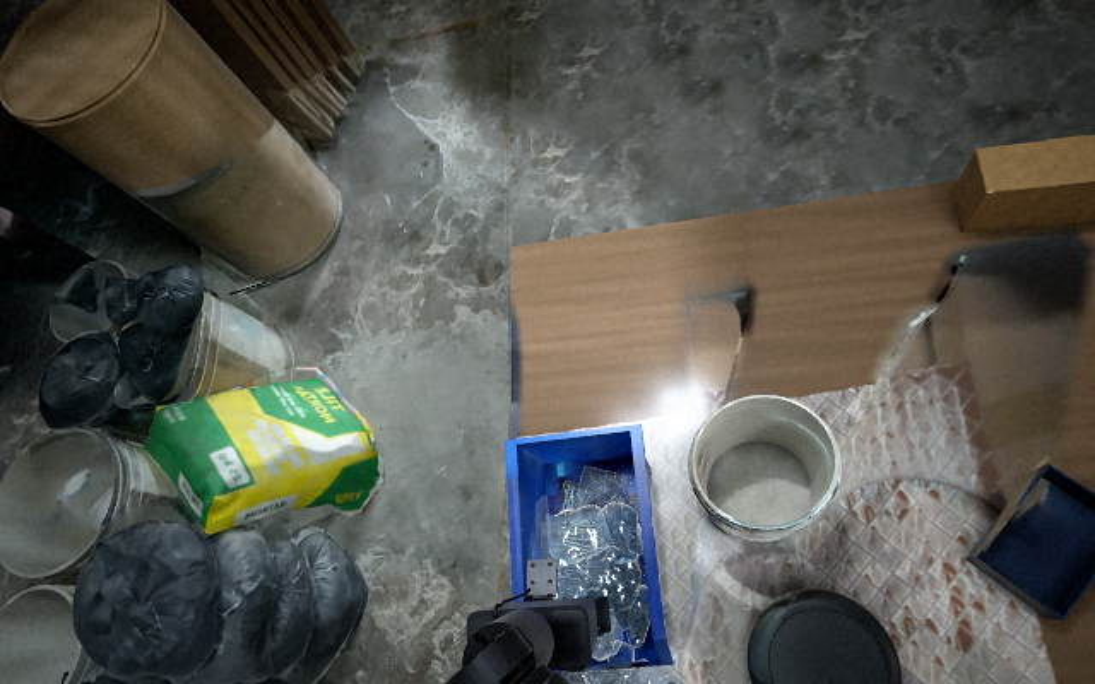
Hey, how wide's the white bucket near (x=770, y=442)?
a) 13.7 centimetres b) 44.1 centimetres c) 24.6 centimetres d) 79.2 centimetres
a) 13.7 centimetres
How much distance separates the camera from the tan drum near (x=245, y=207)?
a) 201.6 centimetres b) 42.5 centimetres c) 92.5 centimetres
a) 201.6 centimetres
